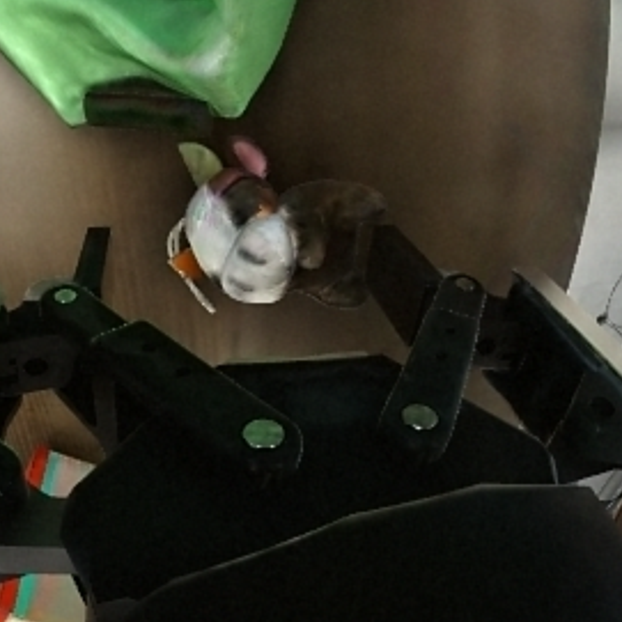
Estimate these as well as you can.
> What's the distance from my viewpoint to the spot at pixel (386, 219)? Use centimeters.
20.2
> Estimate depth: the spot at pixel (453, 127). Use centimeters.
18.8
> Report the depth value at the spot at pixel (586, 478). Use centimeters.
9.1
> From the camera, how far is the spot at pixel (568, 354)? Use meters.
0.113
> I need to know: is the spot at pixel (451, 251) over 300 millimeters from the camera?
No.
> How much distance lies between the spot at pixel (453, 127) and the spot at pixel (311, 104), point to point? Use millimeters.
58
